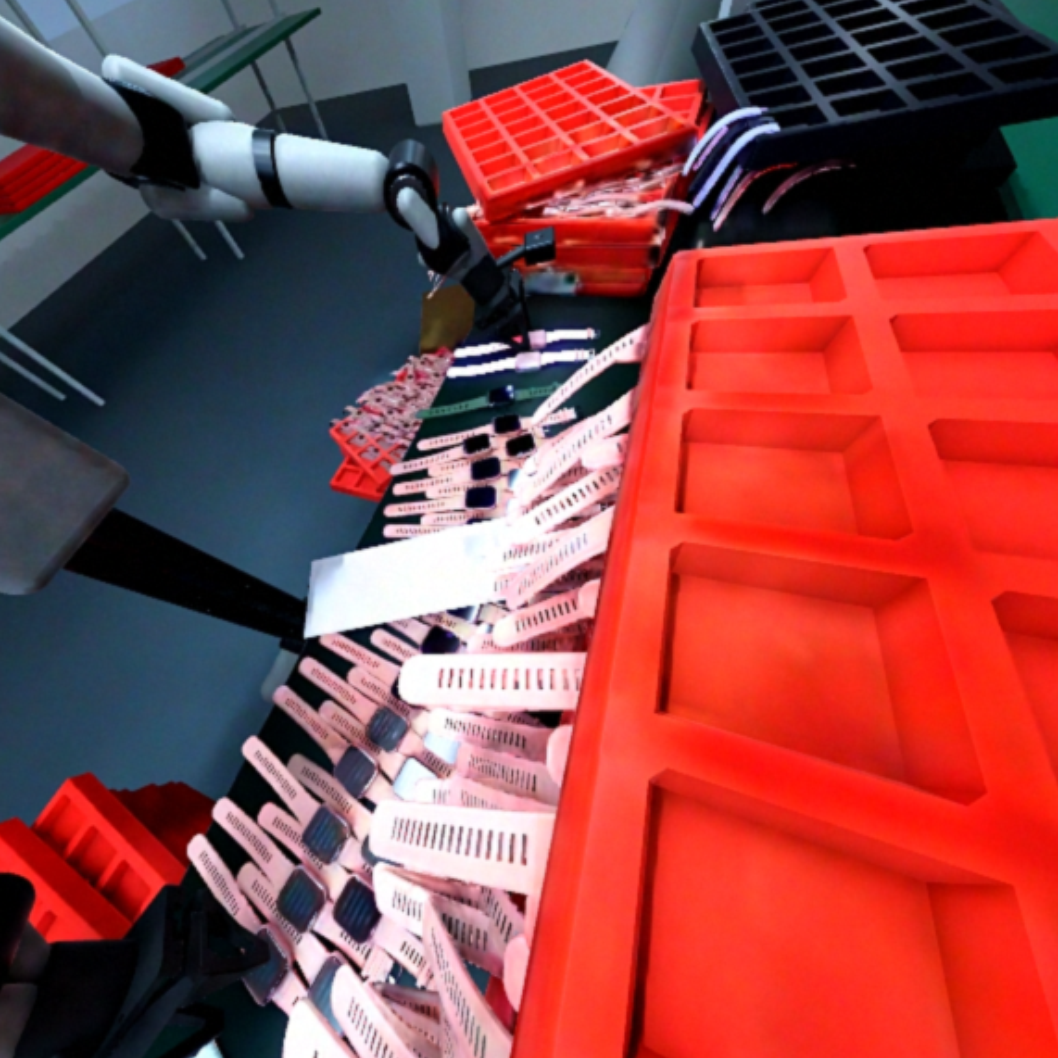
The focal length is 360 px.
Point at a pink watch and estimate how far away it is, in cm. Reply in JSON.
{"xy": [362, 899], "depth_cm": 31.9}
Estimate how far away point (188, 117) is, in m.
0.382
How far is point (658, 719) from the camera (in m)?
0.095
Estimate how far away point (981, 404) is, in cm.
12.6
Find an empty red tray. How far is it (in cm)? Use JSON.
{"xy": [497, 134], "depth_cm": 68.0}
